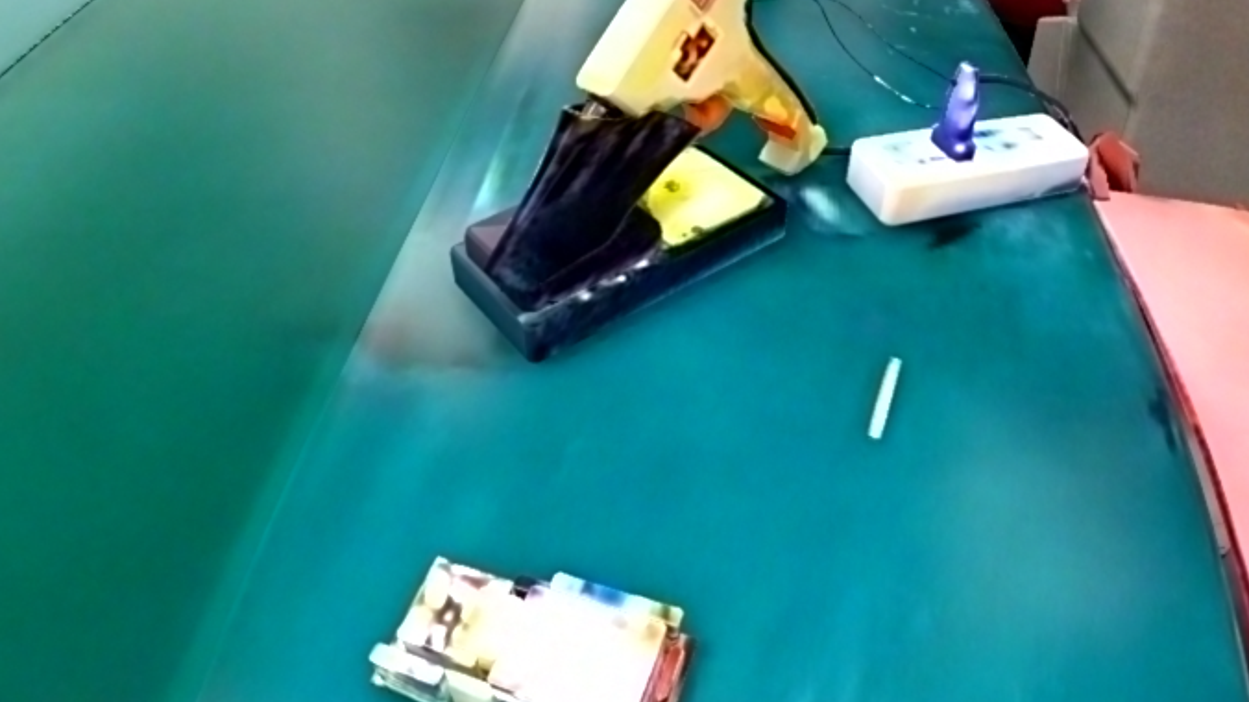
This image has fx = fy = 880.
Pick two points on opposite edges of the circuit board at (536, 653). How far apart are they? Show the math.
Actual size ~ 8.3 cm
Edge pixels: (408, 611), (675, 700)
Size in the image = sqrt((675 - 408)**2 + (700 - 611)**2) = 281 px
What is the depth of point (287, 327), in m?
0.379
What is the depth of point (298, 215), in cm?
43.9
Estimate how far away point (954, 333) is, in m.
0.341
